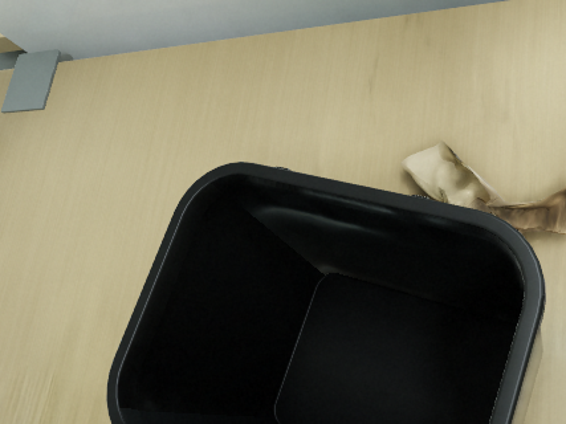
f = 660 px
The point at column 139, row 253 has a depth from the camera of 55.7cm.
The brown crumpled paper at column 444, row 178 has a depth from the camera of 44.2cm.
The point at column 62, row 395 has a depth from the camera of 54.1cm.
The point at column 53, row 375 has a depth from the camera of 55.2cm.
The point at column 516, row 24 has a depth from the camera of 47.7cm.
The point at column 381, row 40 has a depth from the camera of 52.4cm.
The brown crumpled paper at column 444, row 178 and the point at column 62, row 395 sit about 35.2cm from each other.
